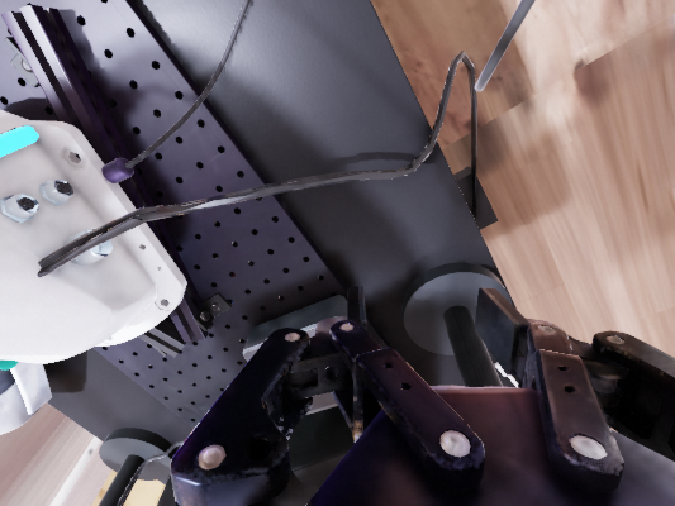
Which of the two, the spot at pixel x=13, y=65 or the spot at pixel x=499, y=354, is further from the camera? The spot at pixel x=13, y=65.
What distance is the spot at pixel x=593, y=215 from the camera at? 108.5 cm.
Please tell me the depth of the spot at pixel x=566, y=397 as seen from the camera. 8.2 cm.
Please estimate how far the spot at pixel x=194, y=454 lies from the spot at pixel x=499, y=354. 11.7 cm.
